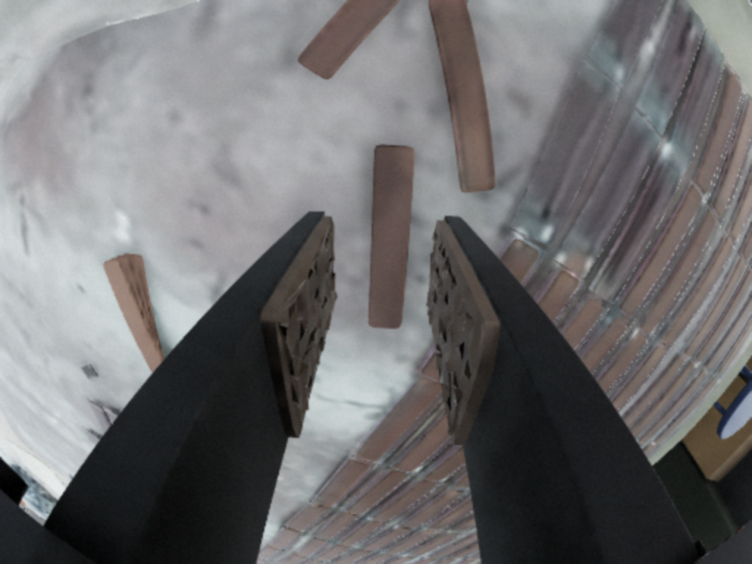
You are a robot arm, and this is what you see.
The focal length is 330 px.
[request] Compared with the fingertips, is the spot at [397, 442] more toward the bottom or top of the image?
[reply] bottom
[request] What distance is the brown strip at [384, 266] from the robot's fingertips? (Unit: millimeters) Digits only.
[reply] 28
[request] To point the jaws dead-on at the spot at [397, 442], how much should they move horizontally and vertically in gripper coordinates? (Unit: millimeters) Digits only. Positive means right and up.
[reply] 8, -107
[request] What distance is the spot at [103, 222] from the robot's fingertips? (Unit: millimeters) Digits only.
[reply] 125
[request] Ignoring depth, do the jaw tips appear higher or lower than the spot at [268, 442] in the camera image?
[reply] higher
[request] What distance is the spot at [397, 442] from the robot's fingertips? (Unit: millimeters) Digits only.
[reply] 109
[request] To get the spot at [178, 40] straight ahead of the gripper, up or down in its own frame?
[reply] up
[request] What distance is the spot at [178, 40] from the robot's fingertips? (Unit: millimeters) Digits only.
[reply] 107
